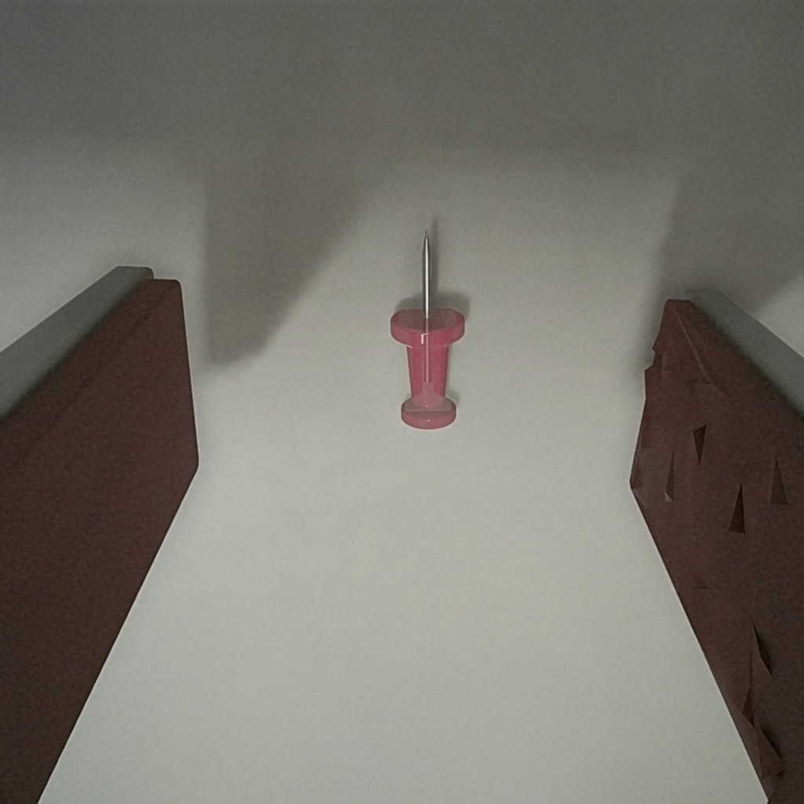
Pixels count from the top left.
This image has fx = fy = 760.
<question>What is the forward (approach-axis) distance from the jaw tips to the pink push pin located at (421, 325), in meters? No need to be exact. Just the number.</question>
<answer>0.01</answer>
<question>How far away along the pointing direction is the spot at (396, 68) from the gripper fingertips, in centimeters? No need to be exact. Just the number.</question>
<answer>2</answer>
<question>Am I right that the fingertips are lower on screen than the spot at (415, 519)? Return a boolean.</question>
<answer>false</answer>
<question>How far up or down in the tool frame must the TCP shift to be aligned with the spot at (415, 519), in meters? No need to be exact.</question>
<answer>0.03 down</answer>
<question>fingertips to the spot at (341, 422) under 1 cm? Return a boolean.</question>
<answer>false</answer>
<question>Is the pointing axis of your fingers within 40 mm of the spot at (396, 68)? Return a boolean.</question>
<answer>true</answer>
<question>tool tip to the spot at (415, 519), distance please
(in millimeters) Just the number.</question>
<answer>31</answer>
